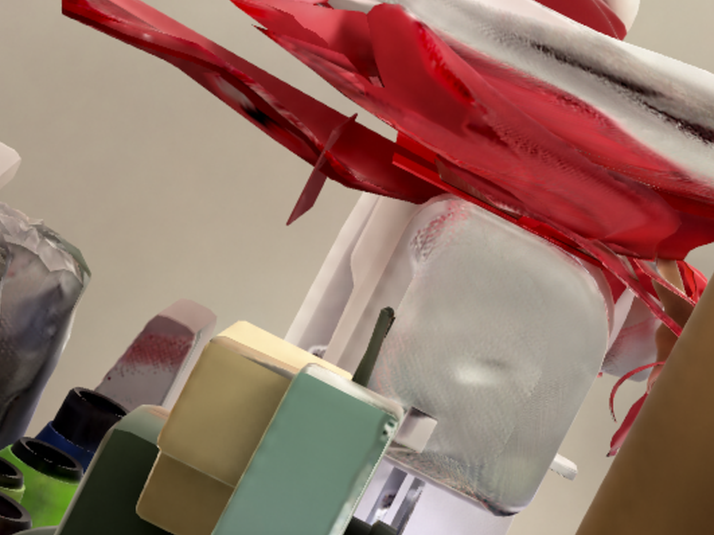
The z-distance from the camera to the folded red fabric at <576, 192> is 109cm.
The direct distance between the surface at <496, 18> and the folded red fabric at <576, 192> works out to 8cm.
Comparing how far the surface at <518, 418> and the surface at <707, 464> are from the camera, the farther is the surface at <518, 418>.
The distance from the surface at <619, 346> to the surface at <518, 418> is 13cm.
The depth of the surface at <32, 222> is 108cm.
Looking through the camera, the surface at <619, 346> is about 121cm away.
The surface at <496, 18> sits 110cm from the camera.
